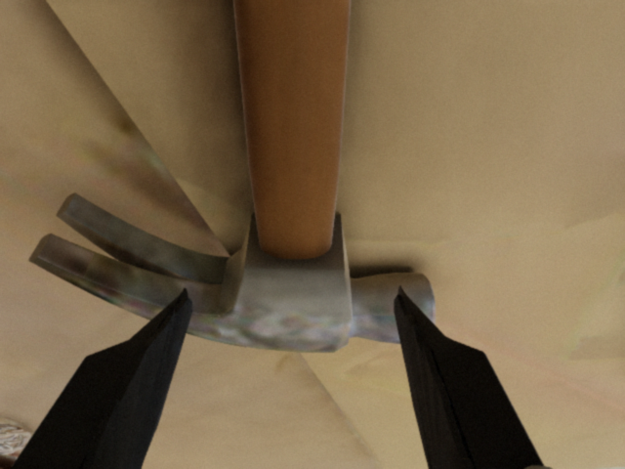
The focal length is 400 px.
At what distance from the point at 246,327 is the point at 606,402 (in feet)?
0.901

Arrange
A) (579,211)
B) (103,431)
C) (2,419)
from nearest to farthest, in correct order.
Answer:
1. (103,431)
2. (579,211)
3. (2,419)

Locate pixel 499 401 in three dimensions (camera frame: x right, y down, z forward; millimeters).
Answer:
(34, 31, 74)

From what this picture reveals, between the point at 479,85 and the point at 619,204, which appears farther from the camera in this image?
the point at 619,204

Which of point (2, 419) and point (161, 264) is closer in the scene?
point (161, 264)

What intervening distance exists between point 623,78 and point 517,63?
29 millimetres

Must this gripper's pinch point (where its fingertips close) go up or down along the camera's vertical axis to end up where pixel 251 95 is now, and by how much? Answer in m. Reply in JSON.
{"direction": "up", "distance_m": 0.047}

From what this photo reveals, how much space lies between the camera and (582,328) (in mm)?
200

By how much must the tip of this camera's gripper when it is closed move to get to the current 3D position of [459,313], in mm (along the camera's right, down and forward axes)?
(75, 19, 67)

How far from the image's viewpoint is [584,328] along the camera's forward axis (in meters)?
0.200

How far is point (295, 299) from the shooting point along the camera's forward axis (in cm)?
12.9

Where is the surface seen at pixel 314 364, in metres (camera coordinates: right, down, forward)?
(0.001, 0.075, 0.230)

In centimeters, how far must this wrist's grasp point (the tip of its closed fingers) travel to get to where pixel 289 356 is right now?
15.5

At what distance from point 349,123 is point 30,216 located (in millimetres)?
140

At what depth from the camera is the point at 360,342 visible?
0.688 feet

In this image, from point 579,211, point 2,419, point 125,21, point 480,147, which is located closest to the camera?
point 125,21

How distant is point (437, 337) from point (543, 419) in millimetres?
283

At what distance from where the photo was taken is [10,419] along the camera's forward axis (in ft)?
1.168

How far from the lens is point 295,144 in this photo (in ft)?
0.299

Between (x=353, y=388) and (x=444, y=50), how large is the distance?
0.214m

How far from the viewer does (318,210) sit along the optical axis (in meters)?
0.108

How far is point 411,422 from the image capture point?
30.7cm

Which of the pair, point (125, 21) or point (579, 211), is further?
point (579, 211)

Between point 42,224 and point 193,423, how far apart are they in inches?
10.39

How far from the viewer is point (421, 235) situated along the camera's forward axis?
148mm

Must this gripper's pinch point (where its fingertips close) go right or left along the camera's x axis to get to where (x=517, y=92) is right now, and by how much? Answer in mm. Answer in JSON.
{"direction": "right", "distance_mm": 60}

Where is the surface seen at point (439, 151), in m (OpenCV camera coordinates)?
(0.038, -0.025, 0.120)
